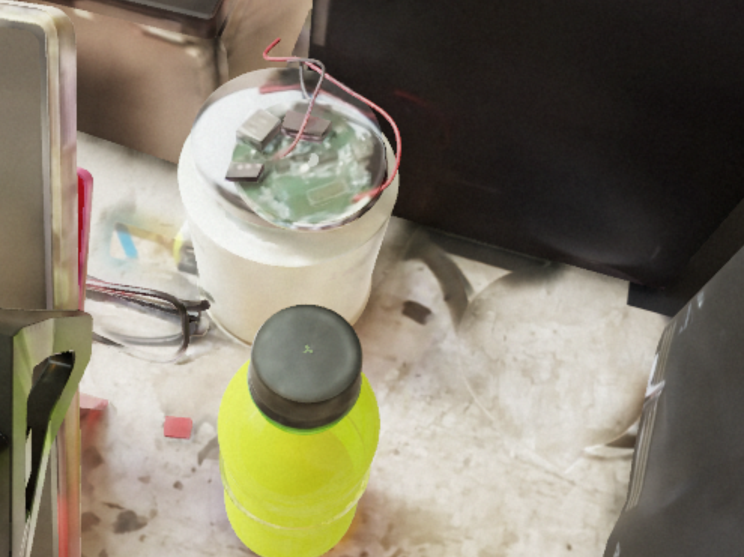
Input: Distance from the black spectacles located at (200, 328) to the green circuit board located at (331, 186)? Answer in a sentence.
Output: My estimate is 116 millimeters.
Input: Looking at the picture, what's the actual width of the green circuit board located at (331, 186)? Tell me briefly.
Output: Looks like 62 millimeters.
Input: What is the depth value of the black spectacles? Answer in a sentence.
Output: The black spectacles sit about 403 millimeters away.
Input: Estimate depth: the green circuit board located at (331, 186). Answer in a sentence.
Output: Its depth is about 324 millimeters.
